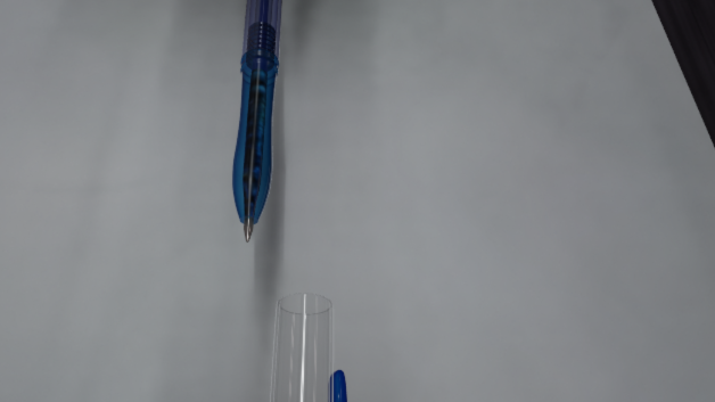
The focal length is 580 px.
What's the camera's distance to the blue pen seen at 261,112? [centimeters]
about 15 centimeters
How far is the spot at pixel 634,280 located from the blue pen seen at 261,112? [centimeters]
about 13 centimeters
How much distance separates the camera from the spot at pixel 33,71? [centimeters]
about 22 centimeters
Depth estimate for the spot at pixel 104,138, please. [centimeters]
about 21 centimeters
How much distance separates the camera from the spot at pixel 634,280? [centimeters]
about 19 centimeters
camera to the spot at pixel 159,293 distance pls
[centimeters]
about 18 centimeters
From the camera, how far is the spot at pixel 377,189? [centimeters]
about 20 centimeters
